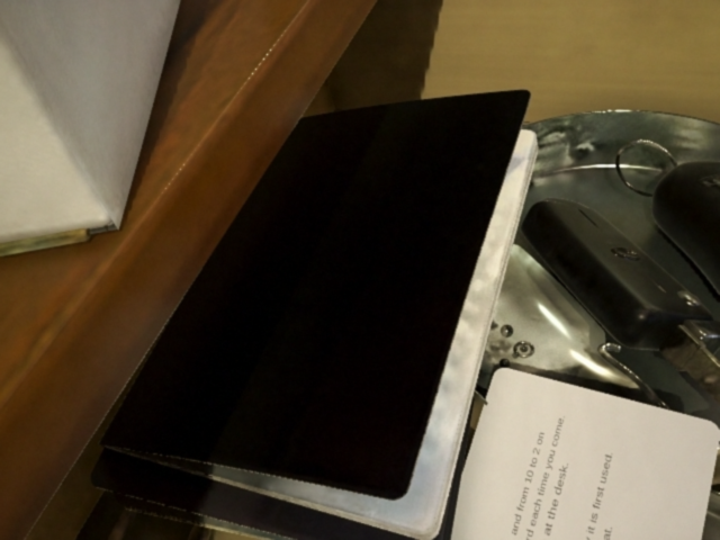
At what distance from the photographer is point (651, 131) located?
0.780 ft

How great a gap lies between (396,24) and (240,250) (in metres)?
0.119

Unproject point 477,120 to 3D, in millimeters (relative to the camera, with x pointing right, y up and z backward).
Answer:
(34, 43, -195)

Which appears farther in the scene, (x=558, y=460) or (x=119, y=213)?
(x=558, y=460)

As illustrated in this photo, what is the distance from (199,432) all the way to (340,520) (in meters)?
0.039

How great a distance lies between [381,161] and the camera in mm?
199

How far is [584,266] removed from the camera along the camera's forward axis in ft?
0.608

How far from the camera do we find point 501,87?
10.49 inches

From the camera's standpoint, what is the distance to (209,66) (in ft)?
0.382

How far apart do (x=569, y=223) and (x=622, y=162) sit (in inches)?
2.72

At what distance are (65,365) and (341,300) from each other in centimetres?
8.9

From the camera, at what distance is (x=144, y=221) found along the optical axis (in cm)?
9.3

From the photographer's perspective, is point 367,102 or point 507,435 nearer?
point 507,435

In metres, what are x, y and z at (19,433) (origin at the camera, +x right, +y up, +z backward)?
(-0.039, -0.019, -0.079)

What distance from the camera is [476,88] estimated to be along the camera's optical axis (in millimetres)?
271

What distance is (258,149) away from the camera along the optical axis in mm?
117

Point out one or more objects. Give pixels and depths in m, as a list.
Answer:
- booklet [306,297]: 0.173 m
- black car key fob [687,210]: 0.207 m
- black flip key [666,317]: 0.172 m

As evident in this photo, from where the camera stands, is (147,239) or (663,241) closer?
(147,239)
